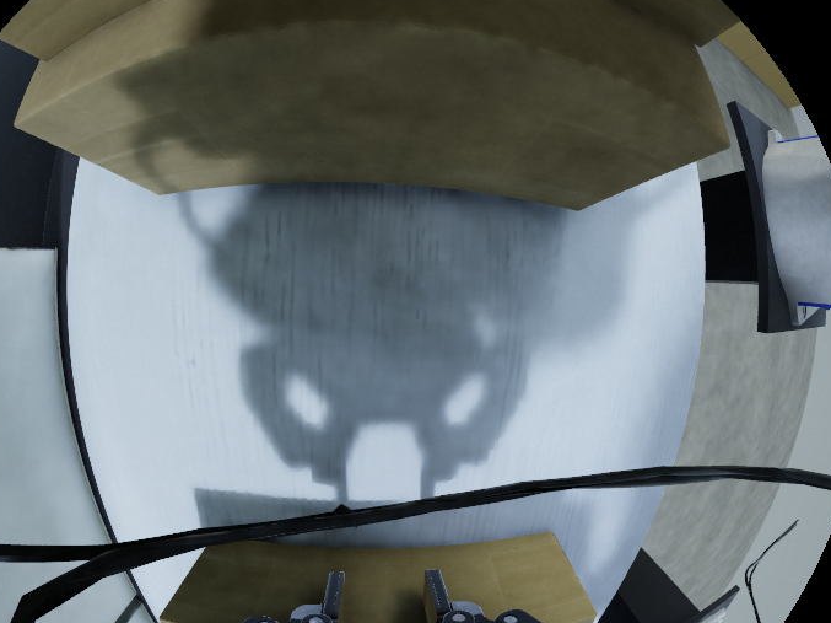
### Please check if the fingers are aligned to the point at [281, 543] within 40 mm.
No

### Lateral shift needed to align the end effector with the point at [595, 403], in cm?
12.4 cm to the right

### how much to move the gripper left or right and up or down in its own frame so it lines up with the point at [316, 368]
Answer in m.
0.033 m to the left / 0.109 m up

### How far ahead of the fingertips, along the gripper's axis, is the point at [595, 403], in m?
0.021 m

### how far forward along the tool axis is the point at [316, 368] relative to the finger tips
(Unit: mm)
14 mm

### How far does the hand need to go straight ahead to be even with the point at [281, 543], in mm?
40 mm

